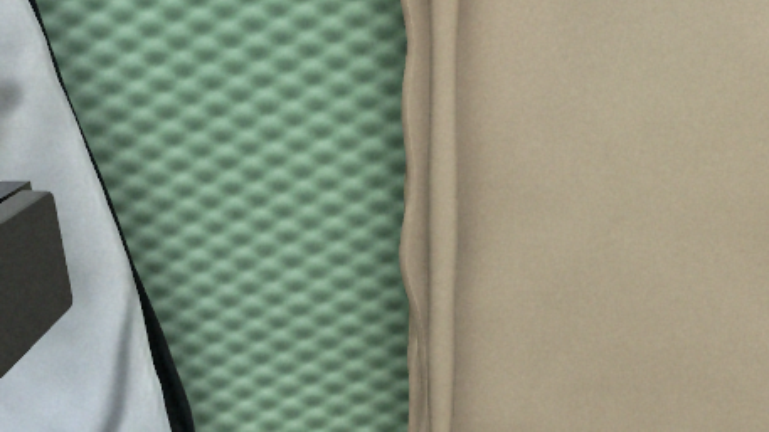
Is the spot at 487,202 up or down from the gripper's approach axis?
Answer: Down
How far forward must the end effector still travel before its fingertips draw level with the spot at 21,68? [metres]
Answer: About 0.060 metres
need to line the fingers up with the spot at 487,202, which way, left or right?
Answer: Right
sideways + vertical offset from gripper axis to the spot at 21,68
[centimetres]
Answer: Left by 7.6 centimetres, then up by 1.0 centimetres
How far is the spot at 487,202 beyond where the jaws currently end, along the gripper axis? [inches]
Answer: About 3.0 inches
